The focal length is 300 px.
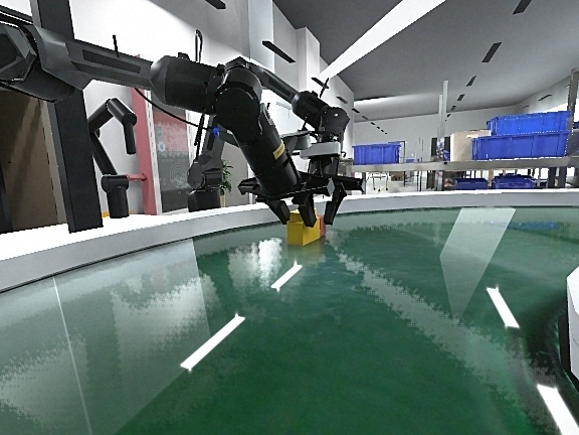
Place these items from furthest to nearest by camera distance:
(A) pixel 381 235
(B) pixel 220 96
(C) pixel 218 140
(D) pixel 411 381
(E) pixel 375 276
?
1. (C) pixel 218 140
2. (A) pixel 381 235
3. (E) pixel 375 276
4. (B) pixel 220 96
5. (D) pixel 411 381

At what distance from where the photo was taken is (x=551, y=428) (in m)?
0.165

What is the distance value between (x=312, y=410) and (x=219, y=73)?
339 mm

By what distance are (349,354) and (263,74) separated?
2.093 ft

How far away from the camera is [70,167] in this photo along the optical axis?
22.71 inches

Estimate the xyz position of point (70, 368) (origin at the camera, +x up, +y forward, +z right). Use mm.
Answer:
(-107, 196, -156)

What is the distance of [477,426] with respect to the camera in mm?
164

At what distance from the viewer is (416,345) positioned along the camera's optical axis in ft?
0.761

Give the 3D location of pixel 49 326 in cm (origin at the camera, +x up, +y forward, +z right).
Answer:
(-10.0, 24.8, -21.9)

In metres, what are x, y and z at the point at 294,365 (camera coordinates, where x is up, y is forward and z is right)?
(-0.101, 0.206, 0.002)

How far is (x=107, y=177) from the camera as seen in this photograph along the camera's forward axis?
1.027m

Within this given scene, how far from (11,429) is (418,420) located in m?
0.219

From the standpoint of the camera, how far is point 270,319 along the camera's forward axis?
266 mm

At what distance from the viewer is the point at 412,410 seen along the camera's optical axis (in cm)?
17.2

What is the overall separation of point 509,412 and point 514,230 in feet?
1.687

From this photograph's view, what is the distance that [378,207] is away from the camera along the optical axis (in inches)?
32.70

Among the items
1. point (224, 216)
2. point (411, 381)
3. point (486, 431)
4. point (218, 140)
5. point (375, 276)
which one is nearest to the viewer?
point (486, 431)

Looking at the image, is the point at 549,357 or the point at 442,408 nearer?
the point at 442,408

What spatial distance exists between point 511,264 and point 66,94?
2.025ft

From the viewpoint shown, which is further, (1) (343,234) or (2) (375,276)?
(1) (343,234)

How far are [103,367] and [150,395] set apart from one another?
52 mm

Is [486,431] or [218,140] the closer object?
[486,431]

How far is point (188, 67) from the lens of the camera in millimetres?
332
